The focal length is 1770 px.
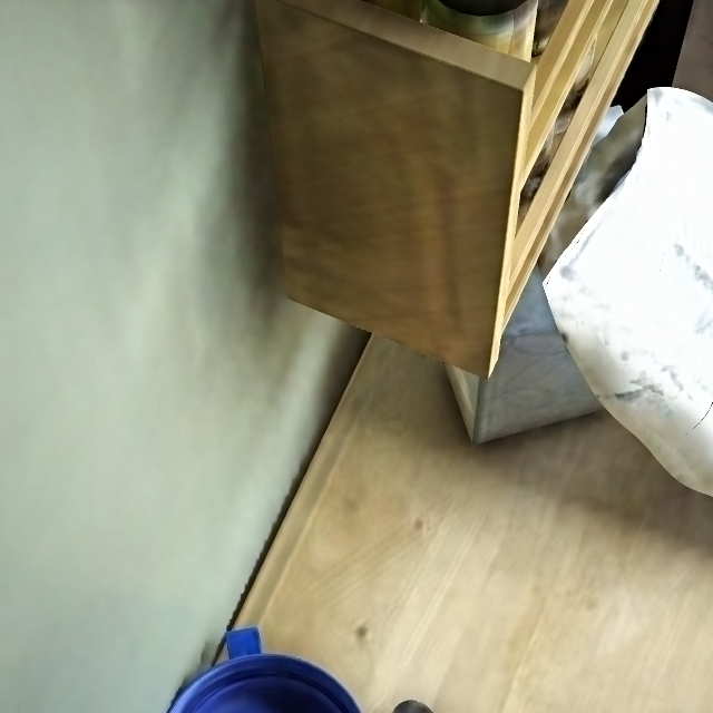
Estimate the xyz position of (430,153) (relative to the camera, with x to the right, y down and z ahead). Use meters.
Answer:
(0.026, -0.073, 0.633)

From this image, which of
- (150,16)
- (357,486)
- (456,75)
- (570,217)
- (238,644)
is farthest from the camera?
(357,486)

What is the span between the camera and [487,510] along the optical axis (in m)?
0.96

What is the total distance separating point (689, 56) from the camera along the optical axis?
4.309ft

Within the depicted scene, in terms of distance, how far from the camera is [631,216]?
831 millimetres

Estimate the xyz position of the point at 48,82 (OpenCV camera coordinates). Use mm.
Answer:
(-81, -72, 464)

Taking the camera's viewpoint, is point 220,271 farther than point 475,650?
No

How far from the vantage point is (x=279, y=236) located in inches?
29.81

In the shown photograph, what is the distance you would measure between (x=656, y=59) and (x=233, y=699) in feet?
4.70

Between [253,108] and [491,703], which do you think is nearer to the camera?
[253,108]

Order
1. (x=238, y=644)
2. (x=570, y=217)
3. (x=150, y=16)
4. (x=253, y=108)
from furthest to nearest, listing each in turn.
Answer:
(x=238, y=644) → (x=570, y=217) → (x=253, y=108) → (x=150, y=16)

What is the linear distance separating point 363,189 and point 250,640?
302 mm

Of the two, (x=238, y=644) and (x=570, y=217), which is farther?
(x=238, y=644)

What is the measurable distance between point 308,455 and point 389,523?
6.7 centimetres

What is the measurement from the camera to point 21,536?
0.57 metres

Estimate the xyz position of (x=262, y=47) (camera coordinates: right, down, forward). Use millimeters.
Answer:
(-33, -108, 621)

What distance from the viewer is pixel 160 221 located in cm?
59.4

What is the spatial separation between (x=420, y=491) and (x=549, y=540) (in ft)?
0.24

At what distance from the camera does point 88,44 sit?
1.577 ft

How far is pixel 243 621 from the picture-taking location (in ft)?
3.07

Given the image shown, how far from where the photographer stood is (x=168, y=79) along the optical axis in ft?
1.81

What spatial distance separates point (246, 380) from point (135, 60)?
289 millimetres

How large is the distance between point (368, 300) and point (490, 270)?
8.6 cm
